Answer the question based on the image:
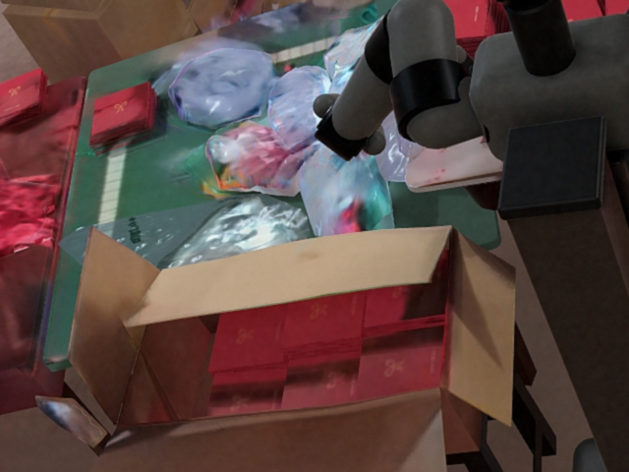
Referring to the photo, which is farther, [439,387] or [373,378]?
[373,378]

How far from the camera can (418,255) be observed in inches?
83.09

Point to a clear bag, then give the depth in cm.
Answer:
(249,149), 265.2 cm

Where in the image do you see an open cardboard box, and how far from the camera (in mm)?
[425,431], 1942 mm

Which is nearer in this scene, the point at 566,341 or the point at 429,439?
the point at 566,341

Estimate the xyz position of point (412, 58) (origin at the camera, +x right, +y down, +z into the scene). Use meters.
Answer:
(0.116, -0.210, 1.506)

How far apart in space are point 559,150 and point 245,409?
1006 millimetres

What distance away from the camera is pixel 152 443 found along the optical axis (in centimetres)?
210.9

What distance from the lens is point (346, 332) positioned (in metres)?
2.183

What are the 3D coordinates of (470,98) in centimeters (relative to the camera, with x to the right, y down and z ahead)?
(17.9, -15.7, 146.0)

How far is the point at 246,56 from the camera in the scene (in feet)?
9.650

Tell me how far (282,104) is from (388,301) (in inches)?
27.08

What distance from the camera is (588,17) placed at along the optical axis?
7.086 ft

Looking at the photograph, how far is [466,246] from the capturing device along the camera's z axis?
2167 mm

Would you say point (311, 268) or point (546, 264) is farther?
point (311, 268)

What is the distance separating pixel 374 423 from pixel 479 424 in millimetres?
220

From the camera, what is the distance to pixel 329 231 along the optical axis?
2455 millimetres

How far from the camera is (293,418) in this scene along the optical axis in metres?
2.034

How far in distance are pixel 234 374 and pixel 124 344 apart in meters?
0.208
